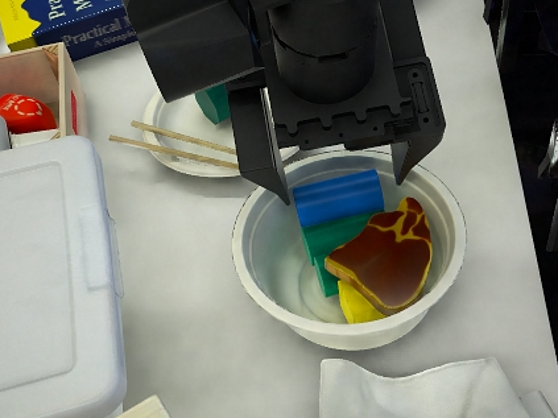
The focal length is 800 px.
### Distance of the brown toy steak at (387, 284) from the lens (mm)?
509 mm.

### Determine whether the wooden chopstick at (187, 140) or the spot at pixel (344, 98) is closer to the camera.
The spot at pixel (344, 98).

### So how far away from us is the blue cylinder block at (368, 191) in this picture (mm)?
545 mm.

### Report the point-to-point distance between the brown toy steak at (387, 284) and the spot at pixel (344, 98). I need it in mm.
127 mm.

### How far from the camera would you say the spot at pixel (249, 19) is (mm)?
374 mm.

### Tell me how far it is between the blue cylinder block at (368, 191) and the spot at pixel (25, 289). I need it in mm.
231 mm.

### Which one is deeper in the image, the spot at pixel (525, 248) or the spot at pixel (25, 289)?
The spot at pixel (525, 248).

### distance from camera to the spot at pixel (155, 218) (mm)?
632 mm.

